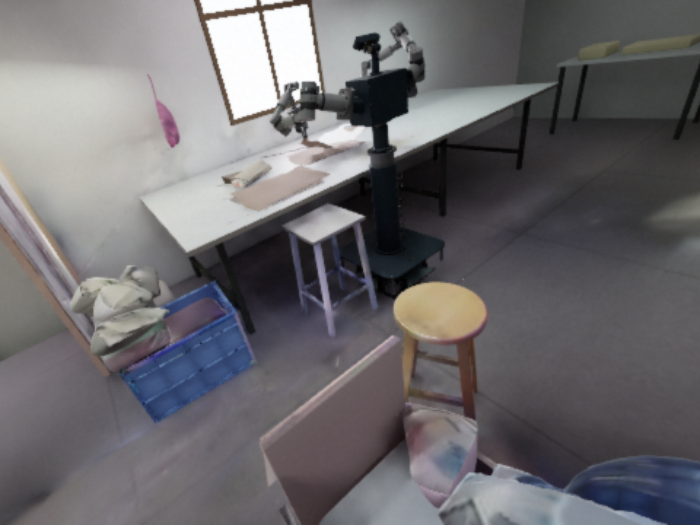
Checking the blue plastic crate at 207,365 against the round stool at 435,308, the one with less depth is the round stool.
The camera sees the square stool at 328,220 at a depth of 6 feet.
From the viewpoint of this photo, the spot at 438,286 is 4 feet away.
